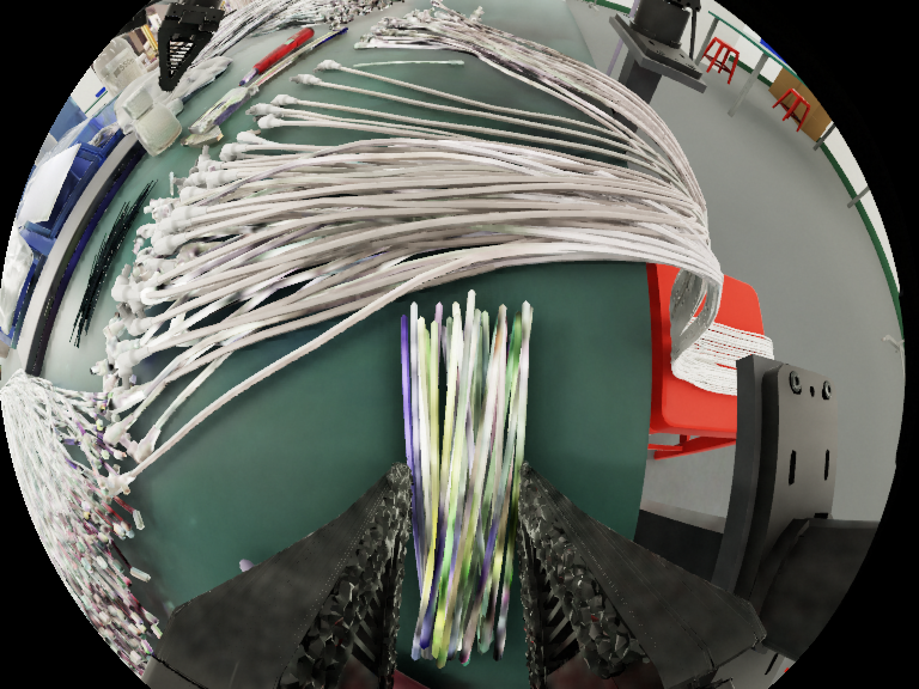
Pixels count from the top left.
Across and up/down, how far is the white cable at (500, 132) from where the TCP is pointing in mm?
21 right, 126 up
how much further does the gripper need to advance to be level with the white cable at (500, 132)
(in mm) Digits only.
102
